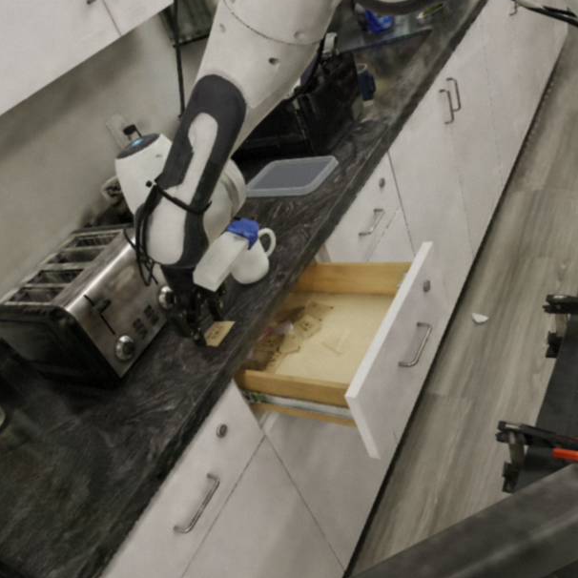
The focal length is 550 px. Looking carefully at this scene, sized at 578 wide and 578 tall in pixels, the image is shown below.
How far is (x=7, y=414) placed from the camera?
1.03 m

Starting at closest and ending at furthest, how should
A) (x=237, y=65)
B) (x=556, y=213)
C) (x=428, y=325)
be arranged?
(x=237, y=65) → (x=428, y=325) → (x=556, y=213)

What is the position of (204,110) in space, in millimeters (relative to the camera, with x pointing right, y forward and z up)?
(-87, 568, 179)

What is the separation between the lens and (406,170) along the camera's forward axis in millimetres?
1584

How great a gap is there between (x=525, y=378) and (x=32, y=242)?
4.895ft

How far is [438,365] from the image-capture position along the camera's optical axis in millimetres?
1948

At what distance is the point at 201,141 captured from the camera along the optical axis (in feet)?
1.93

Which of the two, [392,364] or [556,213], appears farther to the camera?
[556,213]

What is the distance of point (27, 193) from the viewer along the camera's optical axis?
127.3 cm

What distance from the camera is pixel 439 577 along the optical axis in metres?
0.27

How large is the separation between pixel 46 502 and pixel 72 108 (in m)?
0.98

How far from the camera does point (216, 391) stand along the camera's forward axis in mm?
912

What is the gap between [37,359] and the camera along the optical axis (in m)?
1.01

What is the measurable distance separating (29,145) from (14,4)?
16.51 inches

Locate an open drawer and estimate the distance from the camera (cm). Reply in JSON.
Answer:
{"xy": [381, 345], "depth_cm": 91.2}

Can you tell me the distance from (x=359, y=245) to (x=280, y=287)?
1.175ft

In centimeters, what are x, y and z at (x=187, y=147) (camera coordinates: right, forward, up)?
(-11.0, 59.6, 15.0)
